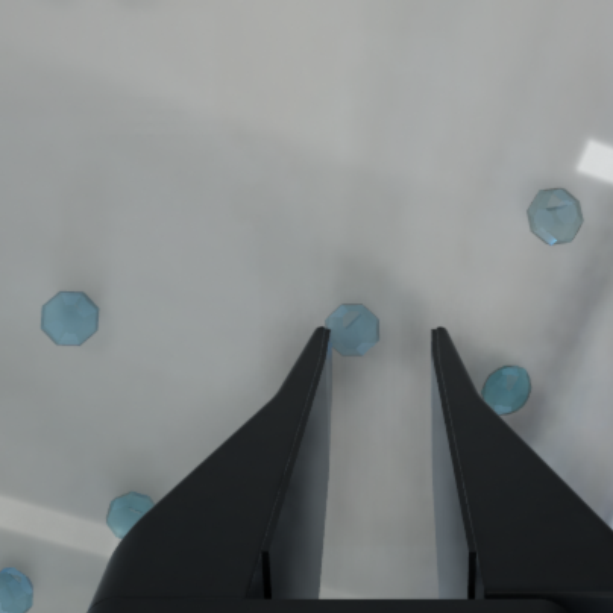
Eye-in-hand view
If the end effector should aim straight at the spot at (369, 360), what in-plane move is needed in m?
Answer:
left: 0.003 and down: 0.004
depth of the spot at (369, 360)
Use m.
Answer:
0.210
